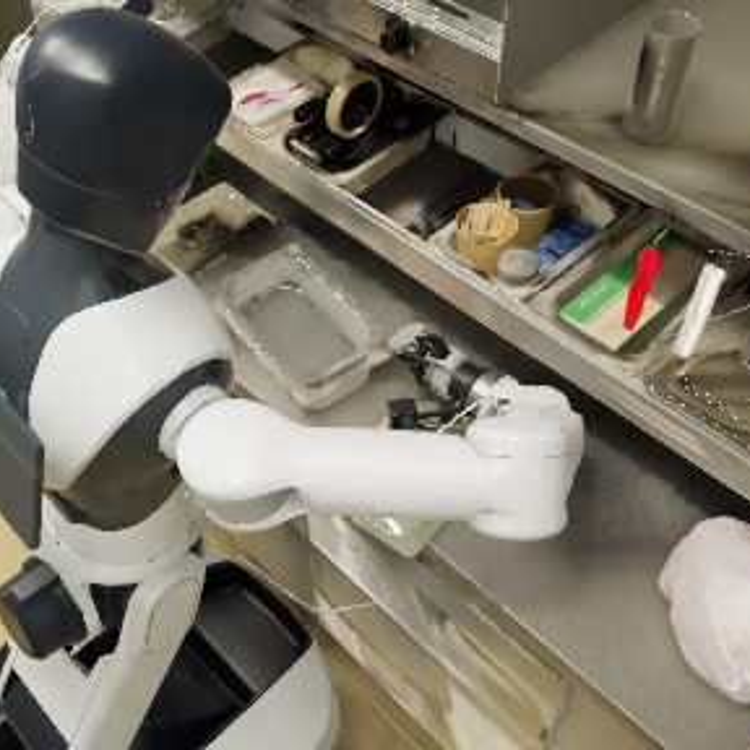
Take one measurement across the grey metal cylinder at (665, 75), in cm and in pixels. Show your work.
Physical size: about 4.8 cm
Endpoints: (635, 68), (684, 80)
Size in pixels = sqrt((684 - 635)^2 + (80 - 68)^2) = 50 px
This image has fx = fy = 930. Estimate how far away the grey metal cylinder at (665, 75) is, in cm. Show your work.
Depth = focal length * physical size / size in pixels = 930 * 4.8 / 50 = 89.3 cm
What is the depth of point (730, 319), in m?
1.16
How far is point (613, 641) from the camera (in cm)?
116.9
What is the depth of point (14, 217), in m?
1.20
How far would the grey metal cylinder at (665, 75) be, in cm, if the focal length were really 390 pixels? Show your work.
Depth = focal length * physical size / size in pixels = 390 * 4.8 / 50 = 37.4 cm
